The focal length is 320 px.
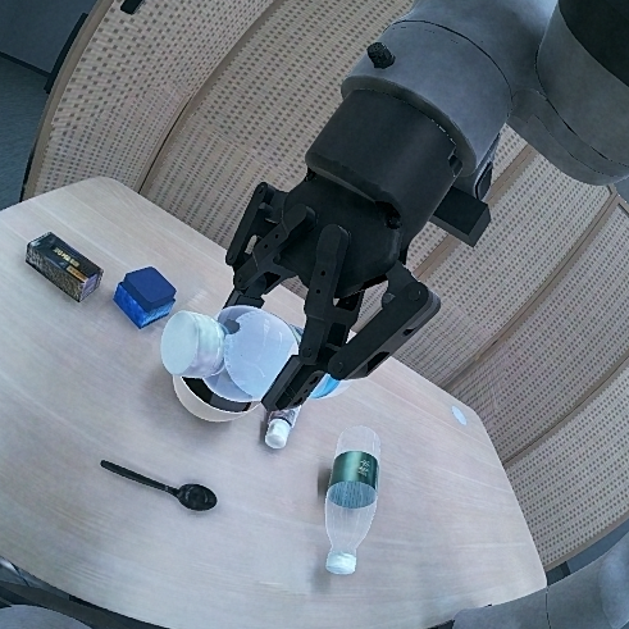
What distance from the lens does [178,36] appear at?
46.4 cm

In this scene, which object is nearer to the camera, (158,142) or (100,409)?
(100,409)

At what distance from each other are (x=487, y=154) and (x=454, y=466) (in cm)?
70.9

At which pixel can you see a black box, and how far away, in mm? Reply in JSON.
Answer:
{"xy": [62, 258], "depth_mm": 322}

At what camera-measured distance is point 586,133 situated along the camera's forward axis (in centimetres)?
9.9

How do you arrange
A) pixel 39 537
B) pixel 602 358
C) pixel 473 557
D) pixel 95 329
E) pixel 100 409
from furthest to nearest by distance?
pixel 602 358 > pixel 473 557 > pixel 95 329 > pixel 100 409 > pixel 39 537

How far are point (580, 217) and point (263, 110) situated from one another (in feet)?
4.192

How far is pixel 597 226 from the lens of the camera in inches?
37.04

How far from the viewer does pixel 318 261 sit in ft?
0.499

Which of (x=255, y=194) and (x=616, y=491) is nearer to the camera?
(x=255, y=194)

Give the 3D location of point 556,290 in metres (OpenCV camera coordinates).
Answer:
(1.030, -0.104, 1.079)

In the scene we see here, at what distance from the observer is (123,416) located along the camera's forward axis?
11.09 inches

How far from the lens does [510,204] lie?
0.951 meters

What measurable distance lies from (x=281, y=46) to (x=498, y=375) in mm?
1505

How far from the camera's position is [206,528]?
0.250 metres

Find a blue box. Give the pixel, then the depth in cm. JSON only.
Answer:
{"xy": [150, 297], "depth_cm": 37.2}

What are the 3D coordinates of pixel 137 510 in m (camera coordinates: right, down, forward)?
(-0.162, 0.178, 0.220)

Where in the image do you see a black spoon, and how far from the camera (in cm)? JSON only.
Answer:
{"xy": [206, 500], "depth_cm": 26.8}

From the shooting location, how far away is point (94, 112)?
431mm

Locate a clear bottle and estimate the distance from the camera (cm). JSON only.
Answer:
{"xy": [256, 342], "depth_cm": 15.7}

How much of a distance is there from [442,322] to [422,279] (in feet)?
0.702
